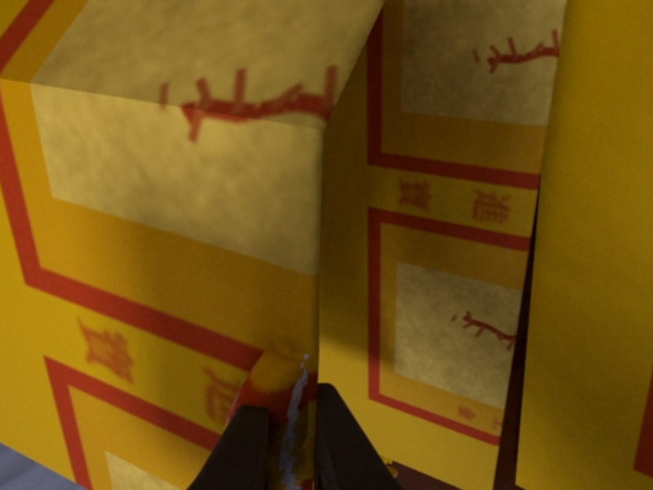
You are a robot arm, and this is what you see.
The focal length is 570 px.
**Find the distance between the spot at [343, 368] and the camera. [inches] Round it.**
around 12 inches

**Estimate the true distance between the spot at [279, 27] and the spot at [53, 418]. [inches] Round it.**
around 5 inches

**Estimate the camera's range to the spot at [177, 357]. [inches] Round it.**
around 4 inches

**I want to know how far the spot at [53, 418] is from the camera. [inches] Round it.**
around 6 inches

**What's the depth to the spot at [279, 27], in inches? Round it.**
around 3 inches

